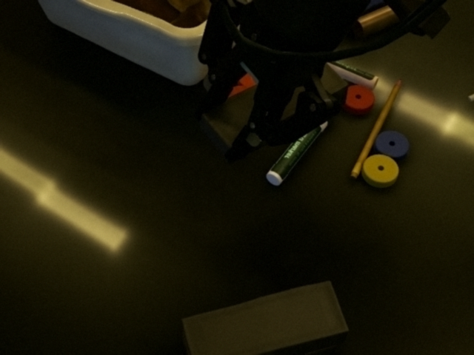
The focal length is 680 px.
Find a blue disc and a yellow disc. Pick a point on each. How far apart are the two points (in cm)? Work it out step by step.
Blue disc: pixel (388, 143), depth ~ 71.8 cm
Yellow disc: pixel (375, 176), depth ~ 69.4 cm
Gap in the image plane ~ 3.9 cm
Depth gap = 71.8 - 69.4 = 2.4 cm
Straight-line distance = sqrt(gap in the image plane**2 + depth gap**2) = sqrt(3.9**2 + 2.4**2) = 4.6 cm
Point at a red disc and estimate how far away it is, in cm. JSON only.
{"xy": [357, 97], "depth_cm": 76.1}
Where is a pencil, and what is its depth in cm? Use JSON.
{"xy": [366, 149], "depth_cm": 71.7}
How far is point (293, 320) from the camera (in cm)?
55.9
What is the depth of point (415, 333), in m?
0.607
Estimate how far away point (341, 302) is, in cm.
62.5
